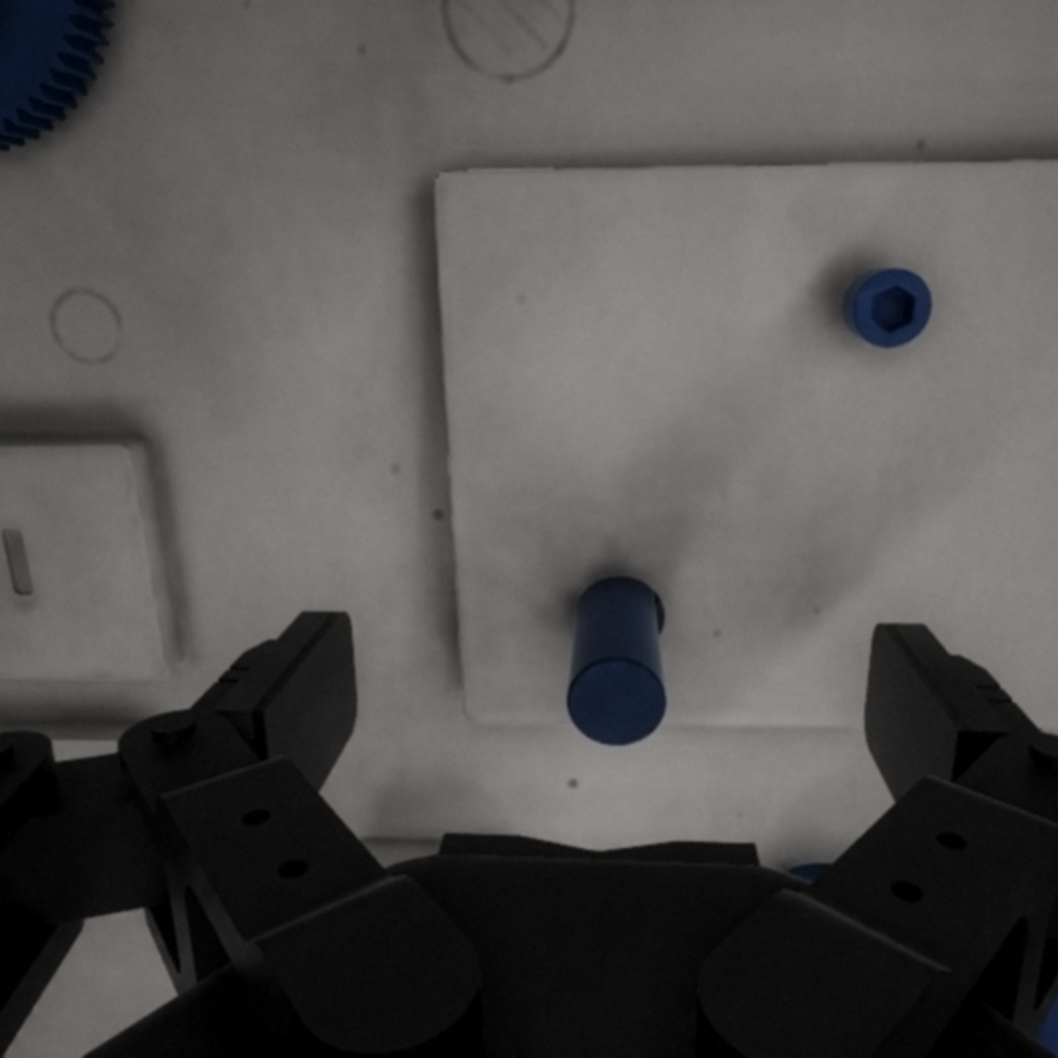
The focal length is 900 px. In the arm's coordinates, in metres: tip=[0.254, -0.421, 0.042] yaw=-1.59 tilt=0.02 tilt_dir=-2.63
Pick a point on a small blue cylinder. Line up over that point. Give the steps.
Small blue cylinder: at (870, 311)
Going straight down, the gripper lands at: (608, 581)
Offset right in the image ~ 0.041 m
Offset up in the image ~ 0.058 m
Image right, in the arm's axes = (cos(yaw), sin(yaw)) = (cos(-1.59), sin(-1.59)) = (-0.019, -1.000)
Image up, in the arm's axes = (-sin(yaw), cos(yaw)) = (1.000, -0.019)
Move = offset right * image right + offset up * image up = 0.041 * (-0.019, -1.000) + 0.058 * (1.000, -0.019) = (0.057, -0.042) m
New position = tip + move = (0.254, -0.421) + (0.057, -0.042) = (0.311, -0.463) m
Distance to move = sqrt(0.057**2 + (-0.042)**2) = 0.071 m
Already lined up (within 0.02 m)? 0.071 >= 0.02, so no
